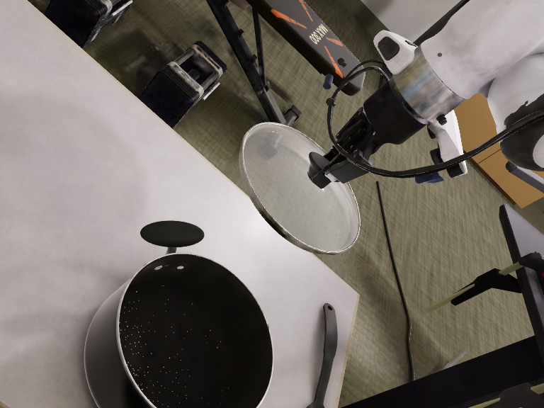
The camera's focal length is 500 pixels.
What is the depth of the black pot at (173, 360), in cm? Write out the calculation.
Real size ≈ 22.6 cm
Edge pixels: (95, 314), (264, 314)
Size in pixels = 264 - 95 = 169 px
Depth = focal length · real size / size in pixels = 500 · 22.6 / 169 = 66.9 cm
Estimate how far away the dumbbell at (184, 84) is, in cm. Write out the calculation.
Real size ≈ 14.5 cm
Edge pixels: (165, 65), (200, 99)
Size in pixels = √((200 - 165)² + (99 - 65)²) = 49 px
Depth = focal length · real size / size in pixels = 500 · 14.5 / 49 = 148.0 cm
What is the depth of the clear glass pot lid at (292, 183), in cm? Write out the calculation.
Real size ≈ 22.8 cm
Edge pixels: (252, 127), (343, 252)
Size in pixels = √((343 - 252)² + (252 - 127)²) = 155 px
Depth = focal length · real size / size in pixels = 500 · 22.8 / 155 = 73.5 cm
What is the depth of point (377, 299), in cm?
190.4
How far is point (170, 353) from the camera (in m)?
0.700
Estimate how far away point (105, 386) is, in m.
0.564
